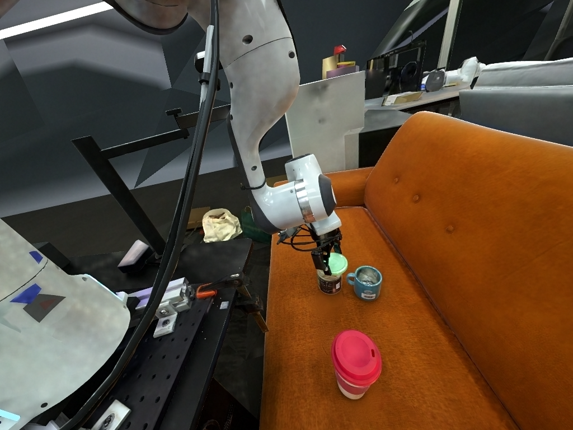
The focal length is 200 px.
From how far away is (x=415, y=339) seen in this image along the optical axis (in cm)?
54.2

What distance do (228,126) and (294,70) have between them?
13.1 centimetres

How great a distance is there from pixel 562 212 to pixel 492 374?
1.202ft

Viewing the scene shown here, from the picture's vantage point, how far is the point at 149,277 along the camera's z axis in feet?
1.64

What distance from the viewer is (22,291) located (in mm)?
210

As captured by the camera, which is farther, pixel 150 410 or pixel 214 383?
pixel 214 383

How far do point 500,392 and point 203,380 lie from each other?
1.946 feet

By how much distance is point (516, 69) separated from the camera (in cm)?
86.3

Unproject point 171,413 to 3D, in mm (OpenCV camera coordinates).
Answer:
(-154, 266, 262)

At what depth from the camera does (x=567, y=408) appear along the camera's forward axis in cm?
31.5

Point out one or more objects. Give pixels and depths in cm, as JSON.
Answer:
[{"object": "blue mug", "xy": [367, 277], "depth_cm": 69.2}]

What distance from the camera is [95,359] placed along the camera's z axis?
0.26 meters

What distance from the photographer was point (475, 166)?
571 mm

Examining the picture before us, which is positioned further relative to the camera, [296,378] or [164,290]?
[296,378]

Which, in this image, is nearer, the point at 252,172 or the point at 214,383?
the point at 252,172

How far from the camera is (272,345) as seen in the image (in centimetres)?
62.1

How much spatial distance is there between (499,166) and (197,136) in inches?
29.18

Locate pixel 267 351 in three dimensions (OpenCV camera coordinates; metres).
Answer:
(-0.059, 0.432, 0.620)
